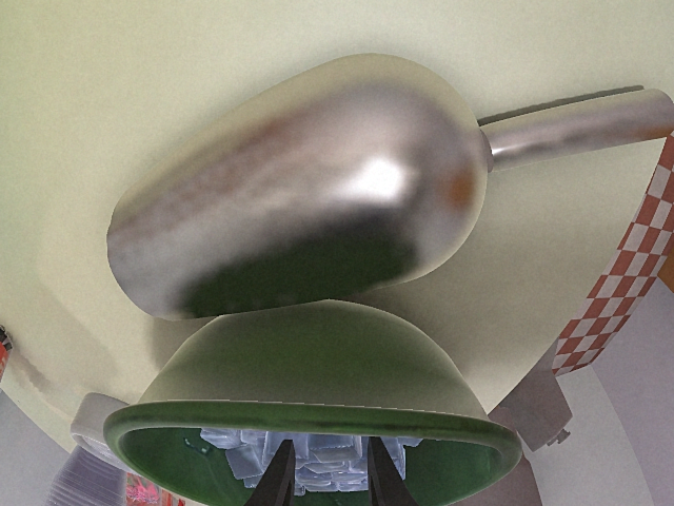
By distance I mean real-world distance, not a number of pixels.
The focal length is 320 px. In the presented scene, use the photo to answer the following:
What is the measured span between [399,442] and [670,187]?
1.67 meters

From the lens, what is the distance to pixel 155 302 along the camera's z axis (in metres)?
0.09

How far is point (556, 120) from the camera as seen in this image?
0.07 meters

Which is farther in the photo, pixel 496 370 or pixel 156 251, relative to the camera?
pixel 496 370

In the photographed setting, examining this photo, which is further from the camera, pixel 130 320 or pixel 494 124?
pixel 130 320

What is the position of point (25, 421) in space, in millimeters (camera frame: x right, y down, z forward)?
(-1414, 763, 774)

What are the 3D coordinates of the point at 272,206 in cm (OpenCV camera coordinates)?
(-1.4, -1.0, 6.8)

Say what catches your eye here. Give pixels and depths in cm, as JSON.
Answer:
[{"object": "silver metal ice scoop", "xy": [283, 187], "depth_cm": 6.7}]

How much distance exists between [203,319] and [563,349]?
6.209 feet

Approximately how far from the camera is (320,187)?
6.6 centimetres

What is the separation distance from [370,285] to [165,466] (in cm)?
14.5

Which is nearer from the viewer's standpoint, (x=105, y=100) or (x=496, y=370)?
(x=105, y=100)

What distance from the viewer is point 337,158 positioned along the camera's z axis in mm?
63

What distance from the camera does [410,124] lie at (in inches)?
2.41

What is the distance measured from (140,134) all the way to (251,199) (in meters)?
0.06

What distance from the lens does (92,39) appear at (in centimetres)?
6.5

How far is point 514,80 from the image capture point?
0.254 feet

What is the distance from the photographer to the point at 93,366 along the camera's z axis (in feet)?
0.54
